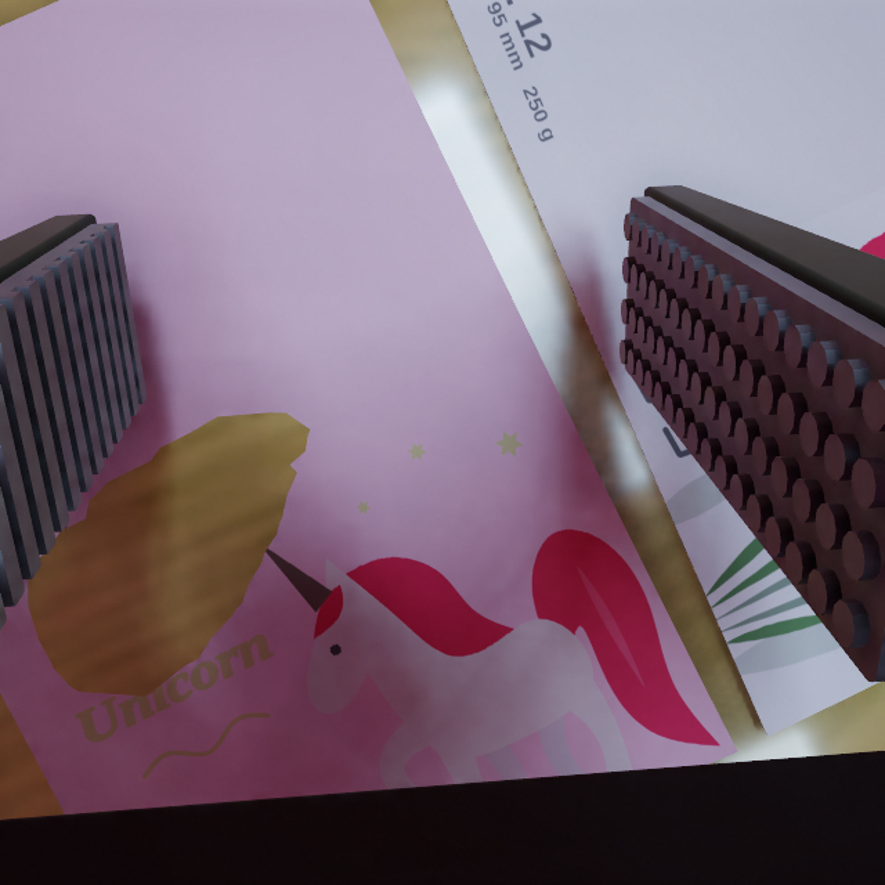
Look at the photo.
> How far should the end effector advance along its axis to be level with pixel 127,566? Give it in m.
Estimated 0.010 m.
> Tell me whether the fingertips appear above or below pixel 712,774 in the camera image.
In the camera image, the fingertips are above pixel 712,774.
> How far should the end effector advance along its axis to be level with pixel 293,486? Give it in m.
Estimated 0.014 m.
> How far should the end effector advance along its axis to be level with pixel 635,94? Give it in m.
Estimated 0.031 m.
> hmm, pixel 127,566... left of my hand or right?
Left, that's it.
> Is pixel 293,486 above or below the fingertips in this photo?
In the photo, pixel 293,486 is below the fingertips.
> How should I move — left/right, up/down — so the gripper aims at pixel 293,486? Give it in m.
It needs 0.014 m to the left and 0.033 m down.
